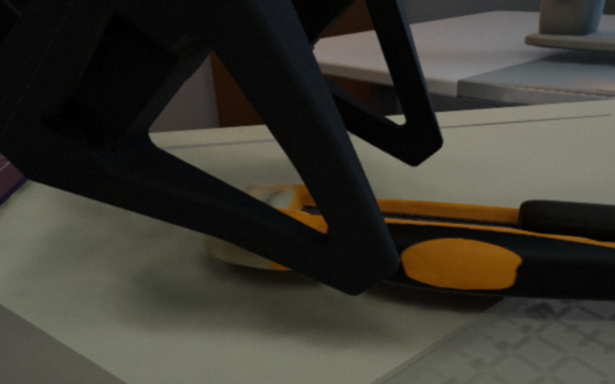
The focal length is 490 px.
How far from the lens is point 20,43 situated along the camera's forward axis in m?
0.089

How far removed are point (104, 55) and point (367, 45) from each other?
1392 mm

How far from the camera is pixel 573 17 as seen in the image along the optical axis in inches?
40.47

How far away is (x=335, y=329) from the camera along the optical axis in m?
0.135

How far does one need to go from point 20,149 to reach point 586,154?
24.6 centimetres

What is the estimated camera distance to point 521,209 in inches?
5.62

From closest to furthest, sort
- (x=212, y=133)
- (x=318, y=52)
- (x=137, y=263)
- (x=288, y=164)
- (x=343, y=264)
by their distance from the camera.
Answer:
(x=343, y=264) < (x=137, y=263) < (x=288, y=164) < (x=212, y=133) < (x=318, y=52)

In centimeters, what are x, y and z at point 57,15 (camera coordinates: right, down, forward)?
(-4.0, -2.8, 8.4)

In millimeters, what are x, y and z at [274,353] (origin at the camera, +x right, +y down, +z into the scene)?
(-8, 43, 128)

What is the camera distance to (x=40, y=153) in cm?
9.9

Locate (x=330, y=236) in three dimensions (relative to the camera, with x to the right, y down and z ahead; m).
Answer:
(0.005, 0.010, 0.108)

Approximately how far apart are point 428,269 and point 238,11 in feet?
0.279

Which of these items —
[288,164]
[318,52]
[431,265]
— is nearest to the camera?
[431,265]

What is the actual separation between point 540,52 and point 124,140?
1274mm

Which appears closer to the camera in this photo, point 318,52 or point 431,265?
point 431,265

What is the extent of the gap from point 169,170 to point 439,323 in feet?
0.271

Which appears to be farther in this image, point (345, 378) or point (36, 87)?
point (345, 378)

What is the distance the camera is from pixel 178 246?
0.183m

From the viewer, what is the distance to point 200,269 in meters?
0.167

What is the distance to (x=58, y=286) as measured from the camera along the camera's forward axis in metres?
0.163

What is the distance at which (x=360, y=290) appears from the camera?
0.109 m

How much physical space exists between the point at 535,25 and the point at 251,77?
1.761m

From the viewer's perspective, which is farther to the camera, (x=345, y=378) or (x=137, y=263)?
(x=137, y=263)
